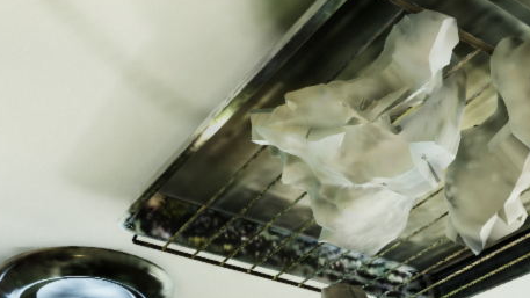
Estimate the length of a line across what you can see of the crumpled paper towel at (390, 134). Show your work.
Physical size ≈ 9.1 cm
Edges: (302, 188), (467, 88)
Apparent size = √((467 - 302)² + (188 - 88)²) = 193 px
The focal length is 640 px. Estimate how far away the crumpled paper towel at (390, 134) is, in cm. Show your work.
Depth = focal length × physical size / apparent size = 640 × 9.1 / 193 = 30.2 cm
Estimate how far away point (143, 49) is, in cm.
31.0
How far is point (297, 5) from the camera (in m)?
0.287
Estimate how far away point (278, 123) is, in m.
0.293
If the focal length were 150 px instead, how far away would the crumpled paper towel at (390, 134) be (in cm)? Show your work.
Depth = focal length × physical size / apparent size = 150 × 9.1 / 193 = 7.1 cm
